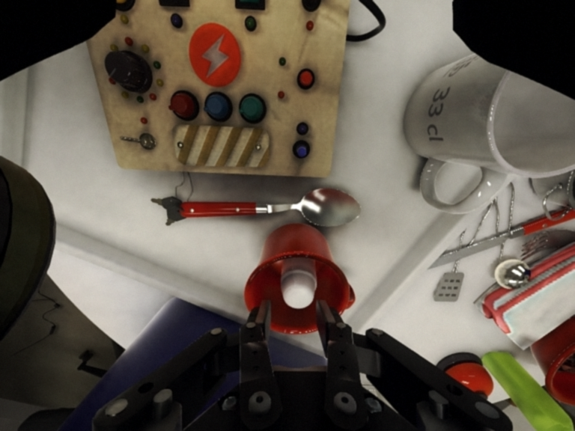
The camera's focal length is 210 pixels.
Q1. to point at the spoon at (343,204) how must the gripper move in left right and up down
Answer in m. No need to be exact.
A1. 0.05 to the right, 0.09 up

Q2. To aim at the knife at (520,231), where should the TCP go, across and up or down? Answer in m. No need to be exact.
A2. 0.26 to the right, 0.06 up

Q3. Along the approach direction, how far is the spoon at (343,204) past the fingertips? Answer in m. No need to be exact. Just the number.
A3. 0.05

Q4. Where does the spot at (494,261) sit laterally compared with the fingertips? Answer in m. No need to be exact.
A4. 0.26 to the right

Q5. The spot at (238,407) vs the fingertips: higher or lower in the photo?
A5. lower

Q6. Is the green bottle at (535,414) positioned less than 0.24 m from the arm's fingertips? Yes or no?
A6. no

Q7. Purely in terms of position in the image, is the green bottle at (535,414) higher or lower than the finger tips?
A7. lower

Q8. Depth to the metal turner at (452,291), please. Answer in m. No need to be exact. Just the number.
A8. 0.27

